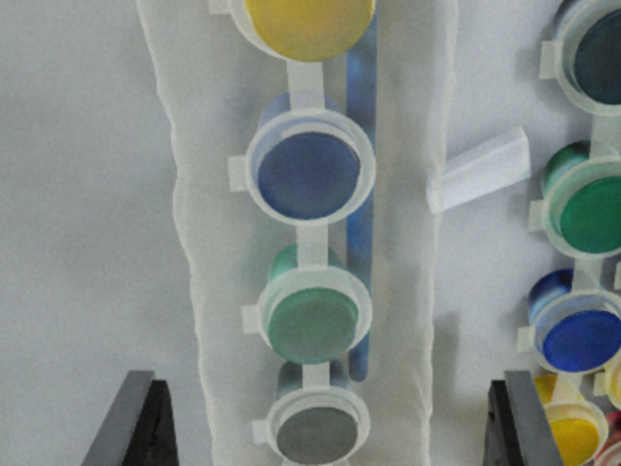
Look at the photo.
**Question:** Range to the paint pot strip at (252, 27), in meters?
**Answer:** 0.111 meters

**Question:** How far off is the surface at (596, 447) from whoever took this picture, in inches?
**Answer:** 6.9 inches

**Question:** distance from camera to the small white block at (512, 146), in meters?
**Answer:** 0.143 meters

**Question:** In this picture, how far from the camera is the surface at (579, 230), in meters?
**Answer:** 0.143 meters

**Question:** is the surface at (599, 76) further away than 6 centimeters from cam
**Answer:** Yep

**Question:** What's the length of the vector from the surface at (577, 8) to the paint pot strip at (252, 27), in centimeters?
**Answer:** 5.1 centimeters

